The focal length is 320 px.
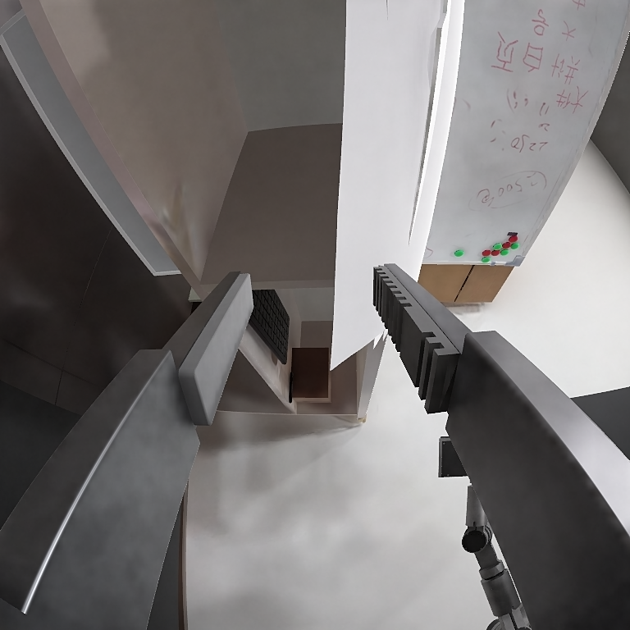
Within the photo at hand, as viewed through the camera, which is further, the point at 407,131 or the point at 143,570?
the point at 407,131

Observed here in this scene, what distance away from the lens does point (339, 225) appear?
11.2 cm

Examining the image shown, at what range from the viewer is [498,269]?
3.138ft

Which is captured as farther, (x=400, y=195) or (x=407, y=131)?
(x=400, y=195)

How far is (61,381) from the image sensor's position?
0.572 meters

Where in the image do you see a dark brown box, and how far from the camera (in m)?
[309, 390], 0.909 m

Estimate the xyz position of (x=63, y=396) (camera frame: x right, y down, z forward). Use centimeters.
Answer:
(-58.3, 18.9, 57.1)

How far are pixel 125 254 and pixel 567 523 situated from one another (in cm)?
102.2

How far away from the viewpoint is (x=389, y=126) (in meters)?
0.091

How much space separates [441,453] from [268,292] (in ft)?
1.469

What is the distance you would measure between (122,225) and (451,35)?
3.056 ft

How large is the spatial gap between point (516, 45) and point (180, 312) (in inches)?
51.17

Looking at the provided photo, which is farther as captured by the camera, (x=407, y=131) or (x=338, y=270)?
(x=338, y=270)

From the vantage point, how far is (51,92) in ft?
1.278

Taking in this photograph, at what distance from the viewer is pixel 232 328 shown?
2.81 inches

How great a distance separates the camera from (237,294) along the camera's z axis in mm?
78

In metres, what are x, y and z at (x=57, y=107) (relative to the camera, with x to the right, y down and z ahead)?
(-0.550, -0.443, 0.425)

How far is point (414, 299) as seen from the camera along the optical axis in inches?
2.71
